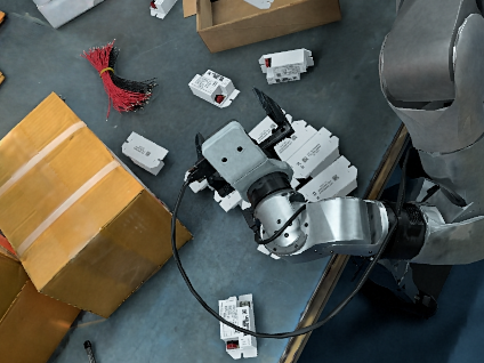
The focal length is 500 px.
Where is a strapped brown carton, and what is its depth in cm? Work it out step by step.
Position in the image: (81, 186)
Endpoints: (21, 261), (123, 162)
Size in the image = sqrt((123 - 21)^2 + (261 - 162)^2) = 142 px
True size: about 17.5 cm
Distance = focal length * true size / size in the image = 500 * 17.5 / 142 = 61.6 cm
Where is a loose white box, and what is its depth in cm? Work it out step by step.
Position in the image: (145, 154)
Endpoints: (126, 142), (164, 164)
Size in the image = sqrt((164 - 126)^2 + (164 - 142)^2) = 44 px
True size: about 7.4 cm
Distance = focal length * true size / size in the image = 500 * 7.4 / 44 = 84.1 cm
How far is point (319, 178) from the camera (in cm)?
68.4
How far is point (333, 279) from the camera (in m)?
0.653
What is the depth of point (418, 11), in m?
0.418
